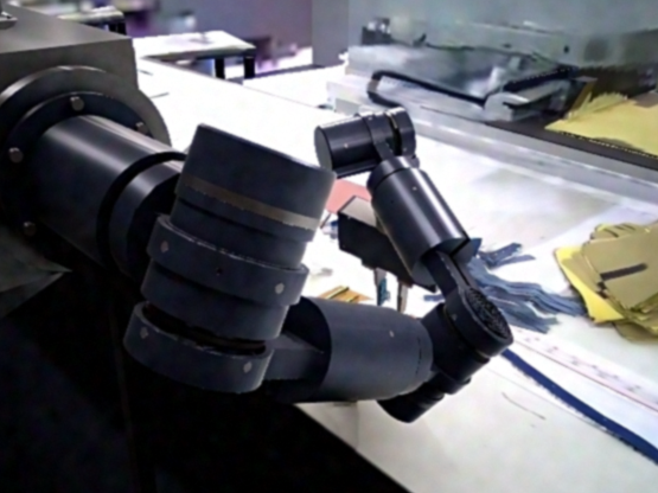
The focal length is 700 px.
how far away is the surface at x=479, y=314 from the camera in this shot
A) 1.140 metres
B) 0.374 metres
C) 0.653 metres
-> C
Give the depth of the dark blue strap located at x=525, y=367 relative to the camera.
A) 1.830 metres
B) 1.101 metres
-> B
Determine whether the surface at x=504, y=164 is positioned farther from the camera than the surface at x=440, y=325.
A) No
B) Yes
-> B
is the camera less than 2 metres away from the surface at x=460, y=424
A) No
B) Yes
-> B
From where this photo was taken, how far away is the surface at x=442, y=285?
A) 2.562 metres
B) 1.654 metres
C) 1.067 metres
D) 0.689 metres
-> D
